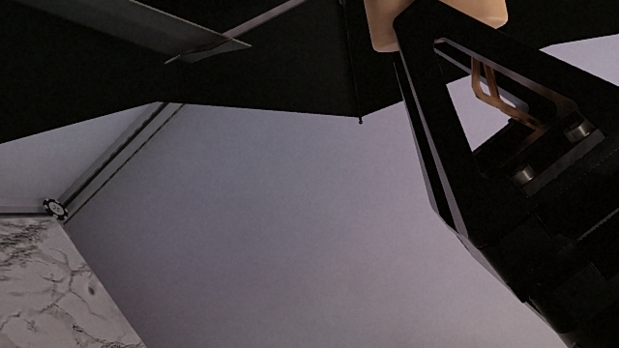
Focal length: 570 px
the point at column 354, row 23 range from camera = 534 mm
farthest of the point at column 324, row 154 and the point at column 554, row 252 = the point at column 324, row 154
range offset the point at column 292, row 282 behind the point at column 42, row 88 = 335 mm
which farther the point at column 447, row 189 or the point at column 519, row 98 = the point at column 519, row 98
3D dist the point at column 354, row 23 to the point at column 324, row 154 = 264 mm
